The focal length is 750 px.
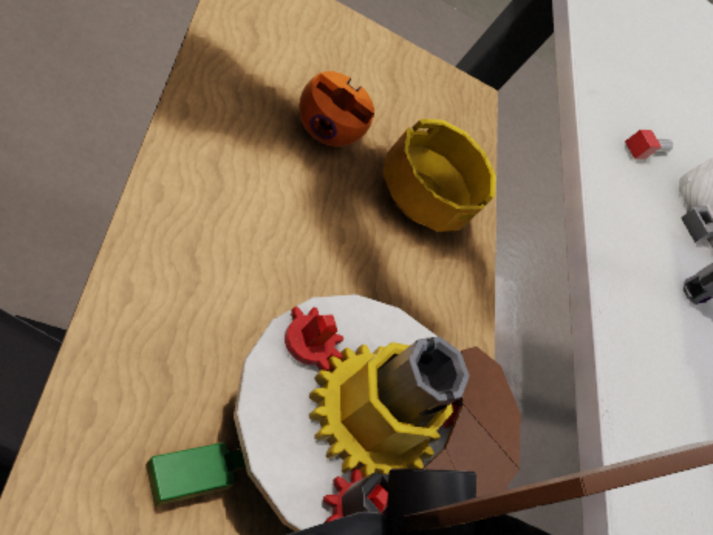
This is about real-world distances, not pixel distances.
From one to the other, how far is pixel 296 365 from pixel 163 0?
1.256m

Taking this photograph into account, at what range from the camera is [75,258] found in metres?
1.111

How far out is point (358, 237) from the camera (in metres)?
0.467

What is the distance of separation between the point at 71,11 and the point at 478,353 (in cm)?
119.6

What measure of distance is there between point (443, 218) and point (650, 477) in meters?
0.352

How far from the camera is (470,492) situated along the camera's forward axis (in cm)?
16.5

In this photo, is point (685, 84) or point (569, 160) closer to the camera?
point (569, 160)

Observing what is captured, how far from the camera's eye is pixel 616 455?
0.354 metres

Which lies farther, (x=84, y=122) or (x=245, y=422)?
(x=84, y=122)

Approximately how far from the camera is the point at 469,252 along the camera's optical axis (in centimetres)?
50.8

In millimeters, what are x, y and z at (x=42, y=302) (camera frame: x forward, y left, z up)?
(1060, 415, -47)

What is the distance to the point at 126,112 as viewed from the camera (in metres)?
1.276

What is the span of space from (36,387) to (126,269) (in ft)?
0.400

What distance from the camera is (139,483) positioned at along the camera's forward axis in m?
0.339

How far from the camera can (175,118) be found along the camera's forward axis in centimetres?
44.7

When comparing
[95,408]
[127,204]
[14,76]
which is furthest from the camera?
[14,76]

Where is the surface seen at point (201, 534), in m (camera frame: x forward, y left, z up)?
(0.340, 0.067, -0.118)
